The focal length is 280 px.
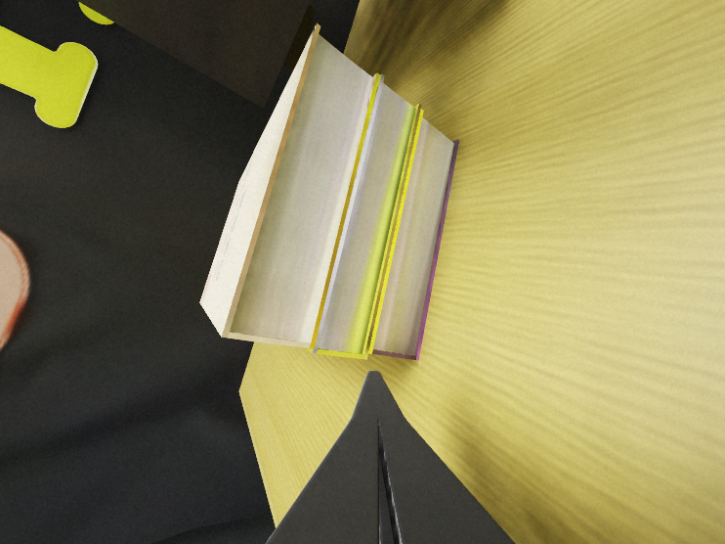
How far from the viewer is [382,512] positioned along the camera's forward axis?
0.082 m

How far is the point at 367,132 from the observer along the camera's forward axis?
0.537ft

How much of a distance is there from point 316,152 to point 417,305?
0.114 metres

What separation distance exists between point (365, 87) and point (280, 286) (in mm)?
131

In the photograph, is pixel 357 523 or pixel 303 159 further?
pixel 303 159

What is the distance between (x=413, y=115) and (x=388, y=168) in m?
0.047

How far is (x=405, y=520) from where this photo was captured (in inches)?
1.83

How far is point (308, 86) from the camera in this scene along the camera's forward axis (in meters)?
0.147

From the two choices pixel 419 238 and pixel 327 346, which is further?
pixel 419 238

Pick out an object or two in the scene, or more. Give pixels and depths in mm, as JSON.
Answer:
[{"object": "yellow book", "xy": [372, 203], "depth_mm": 167}, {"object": "beige book", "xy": [297, 147], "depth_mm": 143}]

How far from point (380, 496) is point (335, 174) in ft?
0.471

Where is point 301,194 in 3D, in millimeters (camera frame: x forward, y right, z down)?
(143, -32, -41)

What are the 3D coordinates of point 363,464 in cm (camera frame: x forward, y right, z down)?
(5.9, 0.0, 4.1)

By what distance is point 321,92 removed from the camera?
0.497 feet

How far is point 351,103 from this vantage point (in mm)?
162

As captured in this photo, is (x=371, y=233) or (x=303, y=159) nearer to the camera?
(x=303, y=159)

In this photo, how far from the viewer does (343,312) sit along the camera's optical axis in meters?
0.155

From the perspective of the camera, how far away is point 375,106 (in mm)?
167
